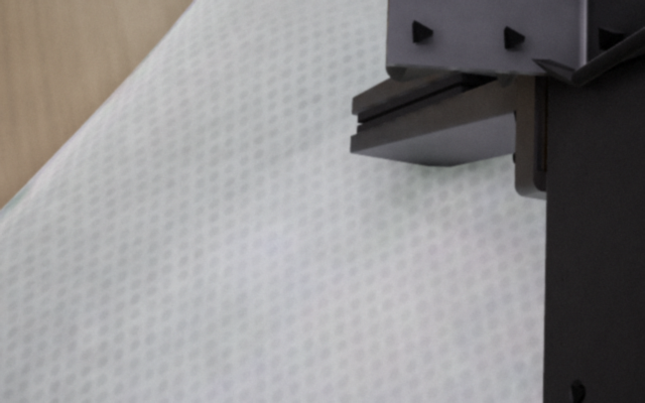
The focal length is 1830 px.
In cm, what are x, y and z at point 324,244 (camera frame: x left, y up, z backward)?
(0.0, -1.0, -41.5)

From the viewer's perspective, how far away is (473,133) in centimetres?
38.0

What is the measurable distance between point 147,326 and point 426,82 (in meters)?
0.085

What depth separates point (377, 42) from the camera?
45.4 centimetres

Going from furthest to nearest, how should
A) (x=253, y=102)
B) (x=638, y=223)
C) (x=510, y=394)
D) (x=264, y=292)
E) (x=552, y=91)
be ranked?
(x=253, y=102) > (x=264, y=292) > (x=510, y=394) > (x=552, y=91) > (x=638, y=223)

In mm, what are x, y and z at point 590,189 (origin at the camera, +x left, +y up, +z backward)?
(-46, 2, -315)

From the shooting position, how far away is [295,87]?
0.448 meters

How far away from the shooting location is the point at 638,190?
0.303 m

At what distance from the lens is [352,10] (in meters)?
0.465

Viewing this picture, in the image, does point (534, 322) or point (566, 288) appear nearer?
point (566, 288)

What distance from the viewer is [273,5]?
47.2 cm

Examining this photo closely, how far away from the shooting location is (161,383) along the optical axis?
1.315 feet

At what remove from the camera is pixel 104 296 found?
16.51 inches

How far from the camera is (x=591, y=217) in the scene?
313 mm

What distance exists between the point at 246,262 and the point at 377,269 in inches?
1.21

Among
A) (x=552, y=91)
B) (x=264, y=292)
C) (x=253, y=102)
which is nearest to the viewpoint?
(x=552, y=91)

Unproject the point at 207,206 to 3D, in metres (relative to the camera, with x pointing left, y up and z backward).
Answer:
(0.027, -0.001, -0.430)

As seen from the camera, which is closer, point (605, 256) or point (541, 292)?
point (605, 256)

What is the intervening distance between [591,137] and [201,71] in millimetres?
166

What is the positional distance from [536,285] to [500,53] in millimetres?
93

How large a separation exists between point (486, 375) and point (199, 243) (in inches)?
3.05
